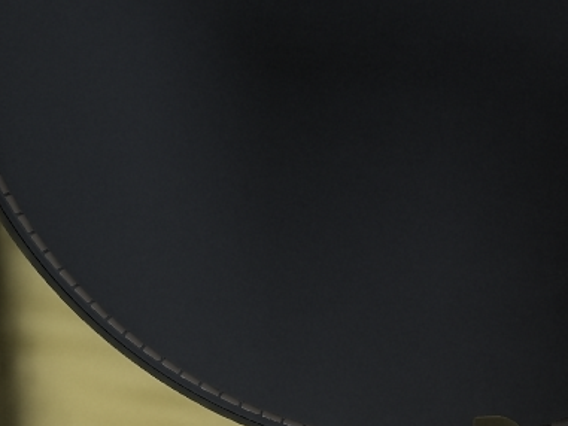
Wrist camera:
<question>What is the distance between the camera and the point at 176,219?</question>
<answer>15.2 cm.</answer>
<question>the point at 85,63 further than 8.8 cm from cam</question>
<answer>Yes.</answer>
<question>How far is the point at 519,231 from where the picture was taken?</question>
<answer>13.4 cm.</answer>
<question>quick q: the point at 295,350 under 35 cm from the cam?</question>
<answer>Yes.</answer>
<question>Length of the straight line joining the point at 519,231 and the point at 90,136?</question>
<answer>5.7 cm.</answer>
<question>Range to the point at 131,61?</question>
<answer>14.2 cm.</answer>
